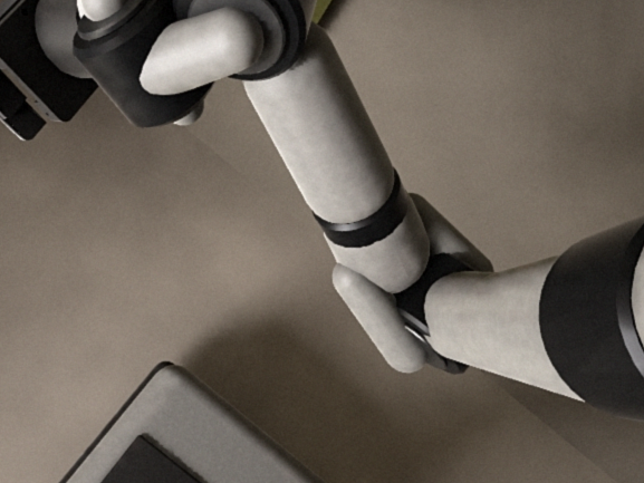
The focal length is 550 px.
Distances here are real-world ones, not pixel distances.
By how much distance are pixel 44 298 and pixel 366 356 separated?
2.377ft

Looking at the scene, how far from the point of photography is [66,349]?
103.1cm

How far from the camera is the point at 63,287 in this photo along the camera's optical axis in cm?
106.5

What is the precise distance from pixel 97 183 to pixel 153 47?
3.290 feet

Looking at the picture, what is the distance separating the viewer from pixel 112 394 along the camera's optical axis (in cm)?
104.0

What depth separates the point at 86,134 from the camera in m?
1.19

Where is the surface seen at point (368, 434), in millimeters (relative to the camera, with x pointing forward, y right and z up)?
(1247, 105, -441)

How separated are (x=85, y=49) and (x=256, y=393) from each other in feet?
3.30

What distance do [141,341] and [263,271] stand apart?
1.054 ft

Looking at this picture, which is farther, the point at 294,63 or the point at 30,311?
the point at 30,311

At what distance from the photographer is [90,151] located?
1.18 m

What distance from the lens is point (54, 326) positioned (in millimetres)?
1035

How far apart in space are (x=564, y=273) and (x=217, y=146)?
1.13 m

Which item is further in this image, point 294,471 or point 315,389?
point 315,389

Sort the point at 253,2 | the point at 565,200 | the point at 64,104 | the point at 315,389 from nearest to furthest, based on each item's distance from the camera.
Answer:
1. the point at 253,2
2. the point at 64,104
3. the point at 565,200
4. the point at 315,389

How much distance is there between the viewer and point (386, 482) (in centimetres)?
122.8

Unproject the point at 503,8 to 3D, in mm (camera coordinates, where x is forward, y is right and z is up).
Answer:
(736, 231, 298)

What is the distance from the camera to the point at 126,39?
0.24 metres

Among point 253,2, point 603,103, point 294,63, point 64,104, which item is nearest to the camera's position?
point 253,2

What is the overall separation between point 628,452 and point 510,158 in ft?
2.98

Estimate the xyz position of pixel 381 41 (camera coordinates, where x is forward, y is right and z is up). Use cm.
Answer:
(86.1, 8.8, 30.4)

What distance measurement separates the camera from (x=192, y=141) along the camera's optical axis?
129.7cm

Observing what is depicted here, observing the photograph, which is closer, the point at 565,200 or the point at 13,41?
the point at 13,41
